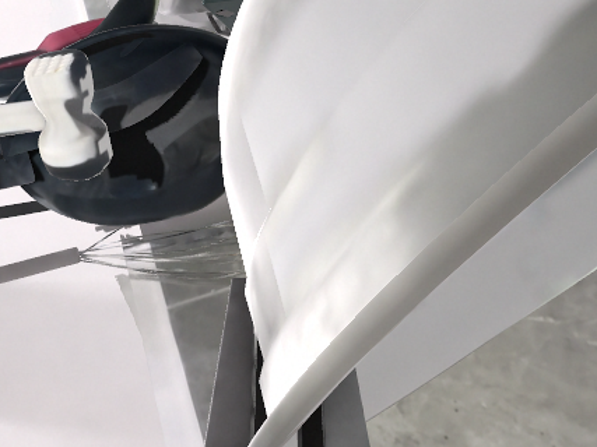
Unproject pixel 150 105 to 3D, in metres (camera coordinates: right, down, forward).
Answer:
(-0.101, -0.081, 0.516)

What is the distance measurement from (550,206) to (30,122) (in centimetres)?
33.5

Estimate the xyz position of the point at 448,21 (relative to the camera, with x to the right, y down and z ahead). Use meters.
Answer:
(0.016, -0.022, 0.084)

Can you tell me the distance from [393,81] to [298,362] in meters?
0.036

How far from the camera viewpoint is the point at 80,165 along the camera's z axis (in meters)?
0.462

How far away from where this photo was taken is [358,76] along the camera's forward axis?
9.5 centimetres

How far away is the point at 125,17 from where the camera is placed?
497mm

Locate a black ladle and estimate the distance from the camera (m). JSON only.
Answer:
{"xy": [109, 106], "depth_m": 0.518}

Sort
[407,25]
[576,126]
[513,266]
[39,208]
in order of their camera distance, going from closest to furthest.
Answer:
[576,126]
[407,25]
[513,266]
[39,208]

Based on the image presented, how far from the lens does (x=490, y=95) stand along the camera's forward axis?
0.251 ft

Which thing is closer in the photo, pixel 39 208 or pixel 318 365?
pixel 318 365

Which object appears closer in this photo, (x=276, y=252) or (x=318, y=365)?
(x=318, y=365)

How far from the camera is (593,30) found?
0.231 ft

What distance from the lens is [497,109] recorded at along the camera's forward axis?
74 millimetres

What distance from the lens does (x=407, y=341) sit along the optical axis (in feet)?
0.705

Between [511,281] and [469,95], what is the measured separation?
0.529 feet

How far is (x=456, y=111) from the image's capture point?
8.0 centimetres

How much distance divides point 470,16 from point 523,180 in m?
0.026
